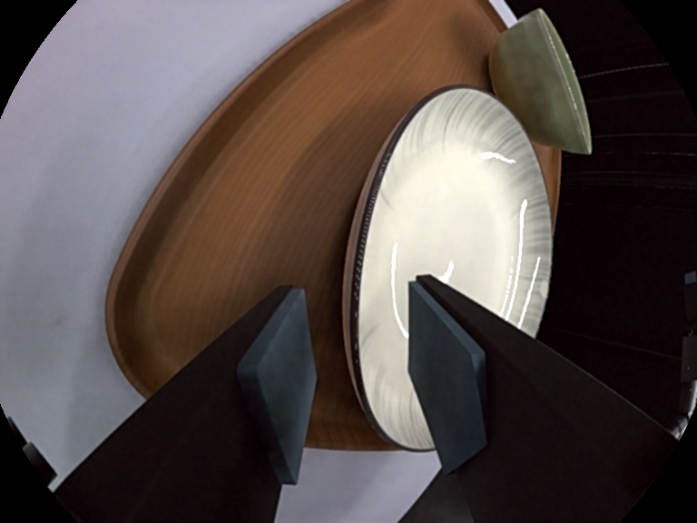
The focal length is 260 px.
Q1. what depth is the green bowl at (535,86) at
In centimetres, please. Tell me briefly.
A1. 10.8 centimetres from the camera.

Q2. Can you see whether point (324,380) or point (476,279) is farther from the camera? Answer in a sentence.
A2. That would be point (476,279).

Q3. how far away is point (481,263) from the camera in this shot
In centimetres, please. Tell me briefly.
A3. 13.5 centimetres or so.

